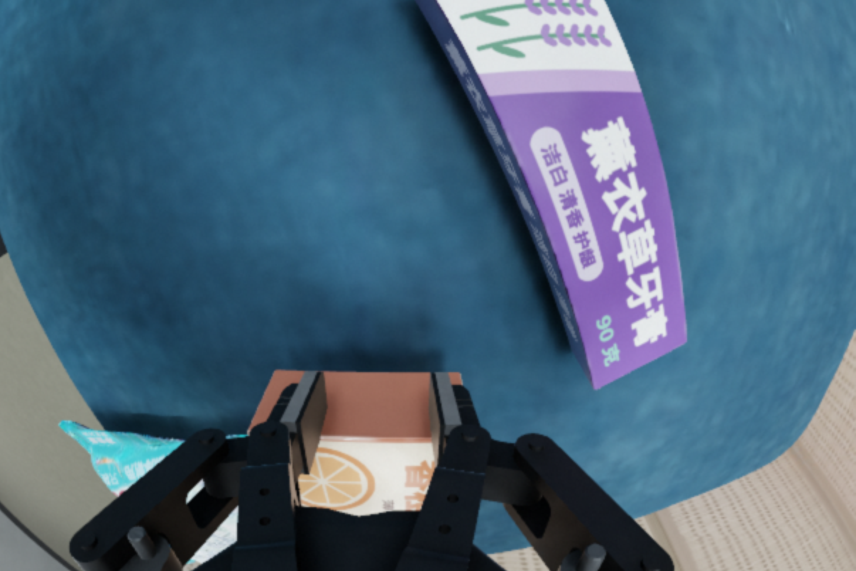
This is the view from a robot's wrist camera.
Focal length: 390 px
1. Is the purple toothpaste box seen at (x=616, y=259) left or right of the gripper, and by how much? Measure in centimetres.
9.3 centimetres to the right.
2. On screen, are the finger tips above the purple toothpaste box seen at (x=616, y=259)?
No.
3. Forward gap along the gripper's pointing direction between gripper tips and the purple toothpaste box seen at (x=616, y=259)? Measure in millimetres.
About 6 millimetres.
